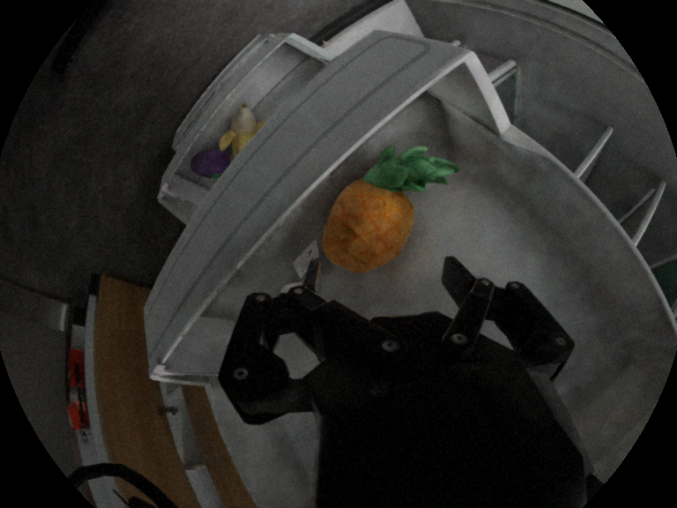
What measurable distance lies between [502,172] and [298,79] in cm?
41.8

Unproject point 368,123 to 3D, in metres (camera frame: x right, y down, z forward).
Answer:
(0.014, -0.061, 0.103)

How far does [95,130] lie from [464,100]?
1178 mm

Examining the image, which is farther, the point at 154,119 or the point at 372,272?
the point at 154,119

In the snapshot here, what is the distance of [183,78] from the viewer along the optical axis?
0.604 m

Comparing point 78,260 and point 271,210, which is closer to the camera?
point 271,210

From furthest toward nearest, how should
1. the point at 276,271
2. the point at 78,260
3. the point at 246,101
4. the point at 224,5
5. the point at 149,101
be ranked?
the point at 78,260 > the point at 149,101 > the point at 224,5 > the point at 246,101 > the point at 276,271

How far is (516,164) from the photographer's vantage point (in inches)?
6.47

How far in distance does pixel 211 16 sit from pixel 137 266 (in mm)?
1333

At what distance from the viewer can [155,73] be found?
1.726ft

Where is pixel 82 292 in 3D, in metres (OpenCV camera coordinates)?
(-1.678, 0.251, 0.934)

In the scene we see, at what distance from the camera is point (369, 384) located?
6.7 centimetres

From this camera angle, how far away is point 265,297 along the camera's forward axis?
4.40 inches

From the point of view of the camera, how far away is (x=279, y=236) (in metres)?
0.250

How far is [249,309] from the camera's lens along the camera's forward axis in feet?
0.336

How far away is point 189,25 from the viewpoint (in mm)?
454

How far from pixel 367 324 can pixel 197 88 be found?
3.397 ft
